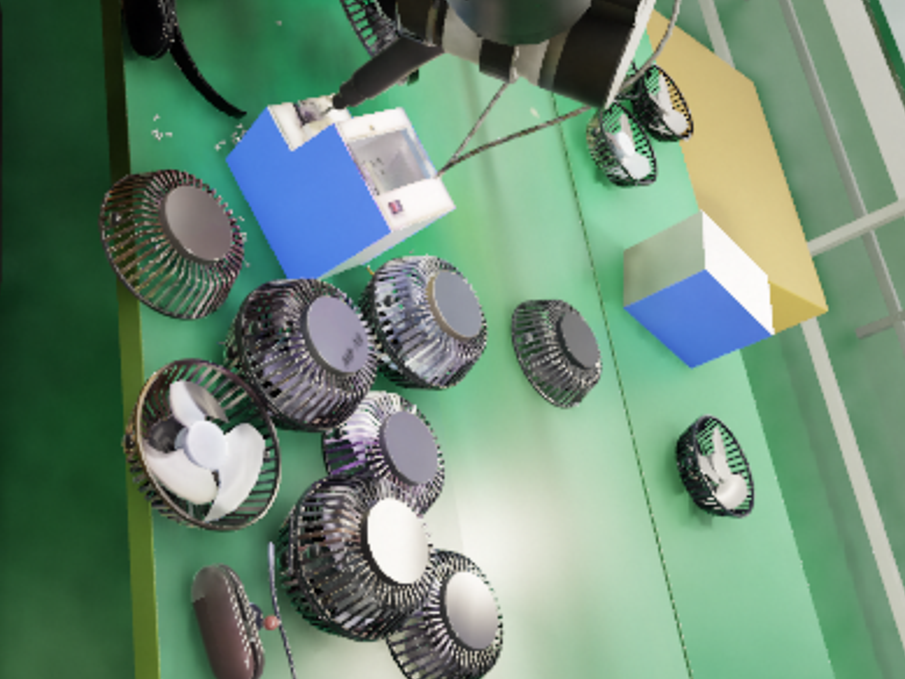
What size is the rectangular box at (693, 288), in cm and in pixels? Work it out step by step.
True size ≈ 20.1 cm
Edge pixels: (664, 230), (726, 353)
Apparent size = √((726 - 664)² + (353 - 230)²) = 138 px
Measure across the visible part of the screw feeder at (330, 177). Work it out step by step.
True size ≈ 18.1 cm
Edge pixels: (256, 217), (416, 132)
Apparent size = √((416 - 256)² + (217 - 132)²) = 181 px
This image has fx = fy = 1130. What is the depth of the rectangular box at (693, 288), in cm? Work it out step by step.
Depth = focal length × true size / apparent size = 1130 × 20.1 / 138 = 164.6 cm
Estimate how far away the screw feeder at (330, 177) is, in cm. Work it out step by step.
Depth = focal length × true size / apparent size = 1130 × 18.1 / 181 = 113.0 cm
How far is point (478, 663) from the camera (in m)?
1.04
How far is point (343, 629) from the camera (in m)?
0.93
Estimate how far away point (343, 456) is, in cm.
105.7
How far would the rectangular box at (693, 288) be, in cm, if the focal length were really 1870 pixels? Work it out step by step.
Depth = focal length × true size / apparent size = 1870 × 20.1 / 138 = 272.4 cm
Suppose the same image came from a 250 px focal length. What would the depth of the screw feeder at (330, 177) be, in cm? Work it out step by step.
Depth = focal length × true size / apparent size = 250 × 18.1 / 181 = 25.0 cm
